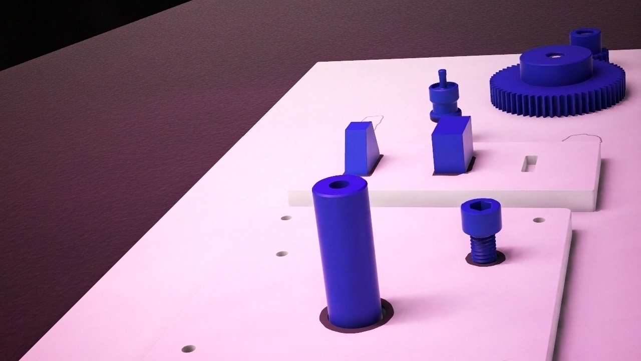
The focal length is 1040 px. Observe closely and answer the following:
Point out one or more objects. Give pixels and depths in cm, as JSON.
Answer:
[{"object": "small blue fastener", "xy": [489, 216], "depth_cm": 31.5}, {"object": "blue stepped cylinder", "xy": [443, 102], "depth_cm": 43.8}]

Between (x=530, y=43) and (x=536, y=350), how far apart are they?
36.7 cm

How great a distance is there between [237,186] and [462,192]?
0.337ft

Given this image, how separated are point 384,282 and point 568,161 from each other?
111mm

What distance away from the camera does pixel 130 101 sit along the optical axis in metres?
0.600

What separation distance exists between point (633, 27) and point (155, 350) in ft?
1.375

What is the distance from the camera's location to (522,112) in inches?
18.72

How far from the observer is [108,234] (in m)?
0.421

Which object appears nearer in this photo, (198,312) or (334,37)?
(198,312)

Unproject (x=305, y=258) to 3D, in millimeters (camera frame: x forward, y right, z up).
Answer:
(343, -5, -26)

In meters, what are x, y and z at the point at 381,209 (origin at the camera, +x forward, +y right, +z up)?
(0.373, 0.022, -0.010)

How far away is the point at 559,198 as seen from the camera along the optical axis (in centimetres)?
37.1

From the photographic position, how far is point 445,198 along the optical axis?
15.11 inches

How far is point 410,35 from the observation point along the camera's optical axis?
0.663 m

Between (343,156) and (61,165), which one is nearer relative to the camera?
(343,156)

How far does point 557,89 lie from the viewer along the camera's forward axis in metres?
0.471

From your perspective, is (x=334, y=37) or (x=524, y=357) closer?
(x=524, y=357)

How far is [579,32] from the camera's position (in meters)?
0.521
